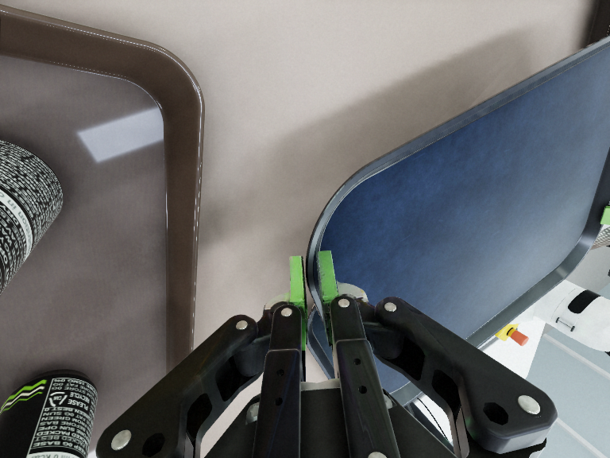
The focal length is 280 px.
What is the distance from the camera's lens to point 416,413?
2.615 feet

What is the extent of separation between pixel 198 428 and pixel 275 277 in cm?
16.7

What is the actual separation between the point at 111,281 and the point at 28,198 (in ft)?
0.31

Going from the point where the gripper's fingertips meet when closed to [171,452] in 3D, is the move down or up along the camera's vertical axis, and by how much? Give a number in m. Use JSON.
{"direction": "down", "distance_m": 0.036}

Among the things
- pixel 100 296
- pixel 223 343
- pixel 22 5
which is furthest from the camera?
pixel 100 296

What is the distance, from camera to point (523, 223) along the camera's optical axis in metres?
0.27

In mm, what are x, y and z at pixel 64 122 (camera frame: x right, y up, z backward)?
(-129, 57, -152)

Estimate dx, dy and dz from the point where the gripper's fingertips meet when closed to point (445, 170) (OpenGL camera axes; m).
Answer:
(0.090, 0.063, -0.027)

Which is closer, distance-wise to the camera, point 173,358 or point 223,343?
point 223,343

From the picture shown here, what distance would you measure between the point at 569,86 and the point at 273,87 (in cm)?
22.0

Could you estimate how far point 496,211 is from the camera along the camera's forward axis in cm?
23.8

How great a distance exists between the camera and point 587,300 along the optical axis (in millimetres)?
608

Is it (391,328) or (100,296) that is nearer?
(391,328)

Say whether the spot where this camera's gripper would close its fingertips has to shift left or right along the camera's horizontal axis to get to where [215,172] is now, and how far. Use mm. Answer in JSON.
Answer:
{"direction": "left", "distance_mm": 67}

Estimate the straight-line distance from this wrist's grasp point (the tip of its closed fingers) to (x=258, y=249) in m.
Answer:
0.09

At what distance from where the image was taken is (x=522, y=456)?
0.08m

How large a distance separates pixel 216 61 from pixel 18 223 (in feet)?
0.44

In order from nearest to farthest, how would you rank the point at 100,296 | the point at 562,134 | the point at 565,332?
the point at 100,296, the point at 562,134, the point at 565,332

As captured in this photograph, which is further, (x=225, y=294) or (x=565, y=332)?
(x=565, y=332)

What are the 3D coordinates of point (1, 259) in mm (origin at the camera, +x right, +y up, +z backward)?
(-98, -10, -92)

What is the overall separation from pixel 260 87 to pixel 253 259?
0.13 metres

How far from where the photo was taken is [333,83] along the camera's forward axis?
0.21m

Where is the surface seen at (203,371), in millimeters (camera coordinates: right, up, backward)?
(-35, -49, -97)

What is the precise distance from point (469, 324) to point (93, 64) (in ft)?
1.23

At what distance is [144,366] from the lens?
0.24 metres

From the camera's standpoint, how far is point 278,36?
0.18m

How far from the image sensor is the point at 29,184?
123 millimetres
